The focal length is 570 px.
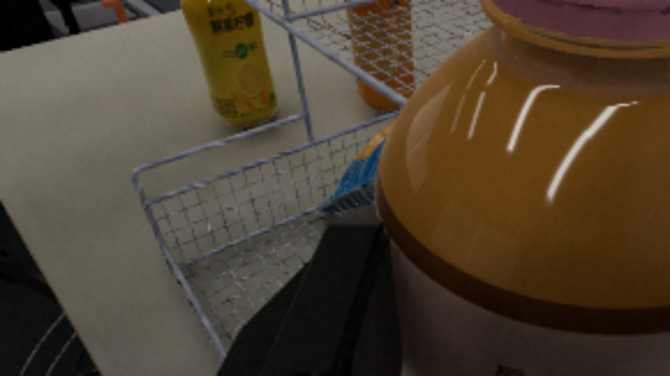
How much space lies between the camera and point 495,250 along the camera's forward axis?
61 millimetres

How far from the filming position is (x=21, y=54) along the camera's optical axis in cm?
81.2

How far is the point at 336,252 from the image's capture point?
7.2 cm

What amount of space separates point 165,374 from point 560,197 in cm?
34.8

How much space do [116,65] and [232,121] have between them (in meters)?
0.244

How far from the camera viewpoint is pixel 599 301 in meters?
0.057

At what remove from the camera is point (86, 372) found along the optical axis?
1.355m

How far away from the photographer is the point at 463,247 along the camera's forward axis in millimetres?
64

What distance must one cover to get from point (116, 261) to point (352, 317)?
426 mm

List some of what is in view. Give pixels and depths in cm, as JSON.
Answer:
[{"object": "yellow drink bottle", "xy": [250, 93], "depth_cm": 57.0}, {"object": "pink-capped drink bottle", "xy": [534, 324], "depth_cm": 6.0}, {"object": "white wire basket", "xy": [151, 217], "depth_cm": 40.2}]

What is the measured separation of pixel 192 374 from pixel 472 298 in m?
0.328

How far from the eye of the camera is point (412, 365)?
86mm

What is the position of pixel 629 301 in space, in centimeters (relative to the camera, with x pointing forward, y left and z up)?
(5.6, -3.2, -1.2)

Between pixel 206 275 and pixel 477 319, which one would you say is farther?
pixel 206 275

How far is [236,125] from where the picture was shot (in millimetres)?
591

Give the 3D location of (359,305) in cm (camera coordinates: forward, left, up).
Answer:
(6.5, -0.3, -1.3)
